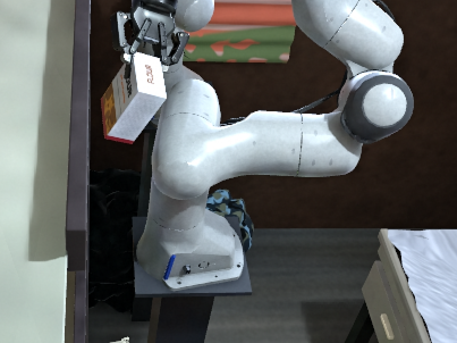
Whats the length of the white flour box 15.9 centimetres
